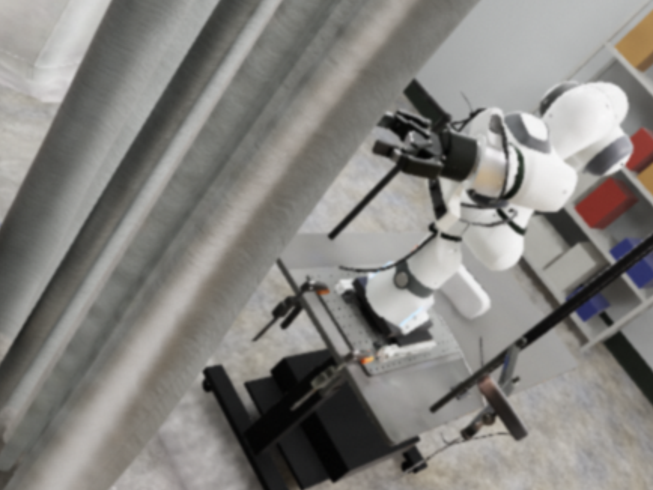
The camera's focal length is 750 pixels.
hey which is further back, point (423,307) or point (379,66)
Point (423,307)
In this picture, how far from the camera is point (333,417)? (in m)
About 2.55 meters
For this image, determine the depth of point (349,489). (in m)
About 2.65 meters
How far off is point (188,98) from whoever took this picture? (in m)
About 1.36 meters
